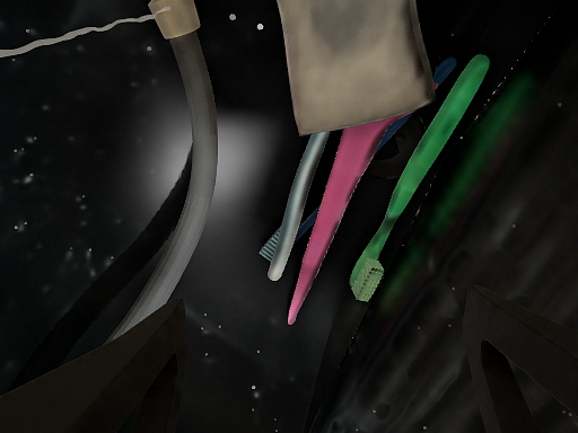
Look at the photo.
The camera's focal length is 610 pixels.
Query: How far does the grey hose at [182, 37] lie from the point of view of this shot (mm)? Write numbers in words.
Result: Three hundred fifty-seven millimetres
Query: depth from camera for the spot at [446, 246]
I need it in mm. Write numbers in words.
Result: Three hundred twenty-four millimetres
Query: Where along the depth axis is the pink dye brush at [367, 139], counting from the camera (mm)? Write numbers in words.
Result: Three hundred eighty millimetres
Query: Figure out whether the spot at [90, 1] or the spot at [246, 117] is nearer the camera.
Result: The spot at [90, 1]
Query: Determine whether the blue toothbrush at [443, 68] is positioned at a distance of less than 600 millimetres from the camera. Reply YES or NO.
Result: YES
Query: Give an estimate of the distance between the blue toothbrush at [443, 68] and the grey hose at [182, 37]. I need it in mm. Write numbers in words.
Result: One hundred fifty-four millimetres
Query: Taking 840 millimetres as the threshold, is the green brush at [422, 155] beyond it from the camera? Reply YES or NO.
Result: NO
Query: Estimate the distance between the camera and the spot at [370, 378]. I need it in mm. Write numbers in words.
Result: Three hundred sixty-six millimetres
